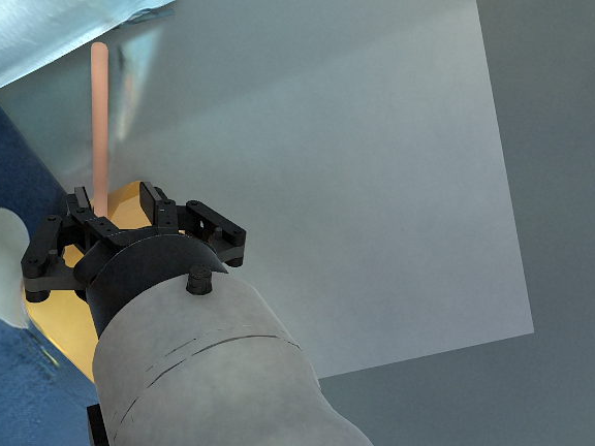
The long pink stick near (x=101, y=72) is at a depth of 31.3cm.
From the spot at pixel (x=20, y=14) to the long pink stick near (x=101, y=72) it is 12.3cm.
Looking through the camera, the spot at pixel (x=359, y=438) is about 15.7cm away.
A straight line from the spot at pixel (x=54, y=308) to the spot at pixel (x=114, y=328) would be 24.6cm long.
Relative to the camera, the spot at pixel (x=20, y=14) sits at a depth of 36.6cm.
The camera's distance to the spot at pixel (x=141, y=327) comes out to 18.5cm.
